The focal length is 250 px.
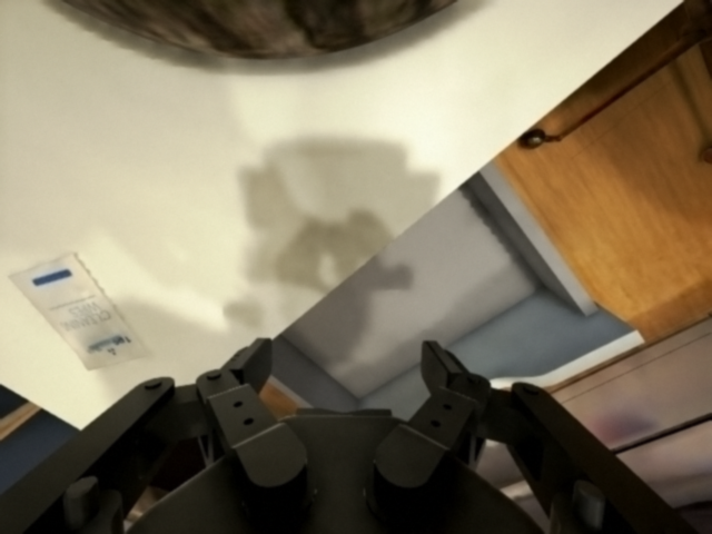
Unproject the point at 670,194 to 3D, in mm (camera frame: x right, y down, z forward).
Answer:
(973, -226, 772)

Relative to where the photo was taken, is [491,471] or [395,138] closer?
[395,138]

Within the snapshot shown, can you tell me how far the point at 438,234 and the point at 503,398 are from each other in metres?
0.198

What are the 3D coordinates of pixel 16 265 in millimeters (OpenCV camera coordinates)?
(-216, -1, 159)

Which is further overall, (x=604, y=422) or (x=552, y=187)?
(x=604, y=422)

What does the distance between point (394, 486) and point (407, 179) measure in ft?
0.367

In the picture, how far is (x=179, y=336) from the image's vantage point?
6.72 inches

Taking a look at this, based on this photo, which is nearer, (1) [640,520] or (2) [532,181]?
(1) [640,520]

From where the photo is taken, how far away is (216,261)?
14.6cm

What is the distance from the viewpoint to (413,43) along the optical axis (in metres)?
0.100

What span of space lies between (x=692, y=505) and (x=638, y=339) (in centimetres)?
98.0

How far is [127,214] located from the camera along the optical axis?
0.138 metres

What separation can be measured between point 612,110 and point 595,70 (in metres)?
0.945

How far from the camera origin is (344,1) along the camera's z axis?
6.9 centimetres

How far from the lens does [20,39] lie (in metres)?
0.110

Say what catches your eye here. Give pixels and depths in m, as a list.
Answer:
- small cleaning wipe sachet [50, 289]: 0.160 m

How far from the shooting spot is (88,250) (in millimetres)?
150

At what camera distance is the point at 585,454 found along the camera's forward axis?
0.212 feet
